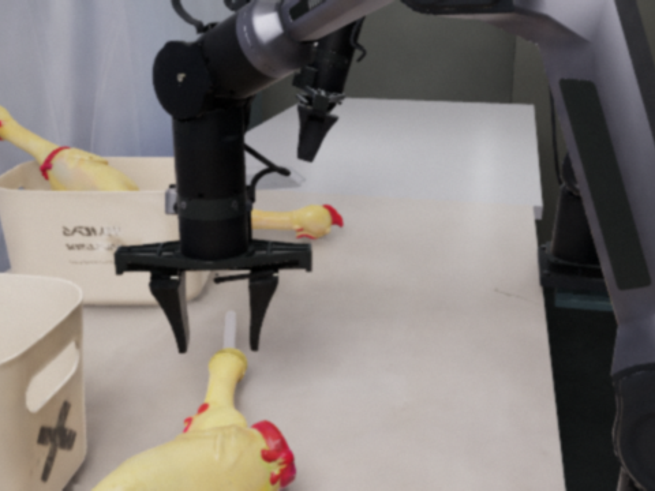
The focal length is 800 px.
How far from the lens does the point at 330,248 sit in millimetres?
1167

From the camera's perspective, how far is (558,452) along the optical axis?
26.32 inches

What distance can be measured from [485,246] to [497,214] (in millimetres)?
172

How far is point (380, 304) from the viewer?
969mm

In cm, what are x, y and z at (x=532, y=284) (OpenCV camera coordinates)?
(26.6, 5.0, 103.4)

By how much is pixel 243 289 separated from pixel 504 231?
45.6 cm

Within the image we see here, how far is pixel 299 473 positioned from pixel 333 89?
58.6cm

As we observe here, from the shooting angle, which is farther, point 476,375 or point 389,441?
point 476,375

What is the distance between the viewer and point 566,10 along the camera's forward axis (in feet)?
1.326

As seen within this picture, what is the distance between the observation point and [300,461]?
0.657 m

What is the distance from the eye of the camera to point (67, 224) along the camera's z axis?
912mm

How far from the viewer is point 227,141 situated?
62.5 cm

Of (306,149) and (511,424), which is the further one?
(306,149)

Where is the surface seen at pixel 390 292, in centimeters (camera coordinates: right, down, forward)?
(8.0, 5.9, 100.7)

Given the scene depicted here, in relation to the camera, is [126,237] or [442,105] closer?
[126,237]

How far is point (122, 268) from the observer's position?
670 millimetres

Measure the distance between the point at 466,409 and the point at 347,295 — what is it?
11.67 inches
